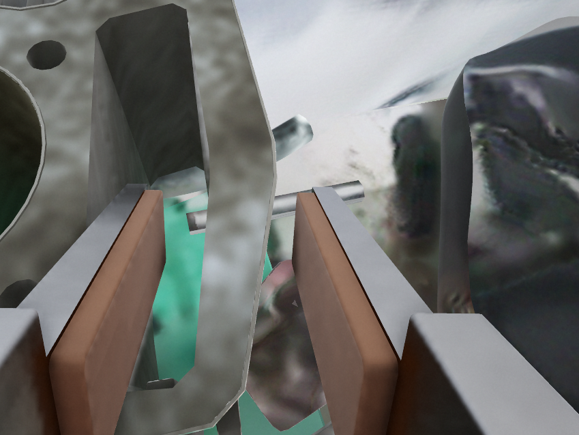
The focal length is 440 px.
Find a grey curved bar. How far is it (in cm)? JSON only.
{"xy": [285, 138], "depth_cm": 19.1}
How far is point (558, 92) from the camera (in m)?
0.165
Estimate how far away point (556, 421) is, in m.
0.026
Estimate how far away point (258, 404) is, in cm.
14.6
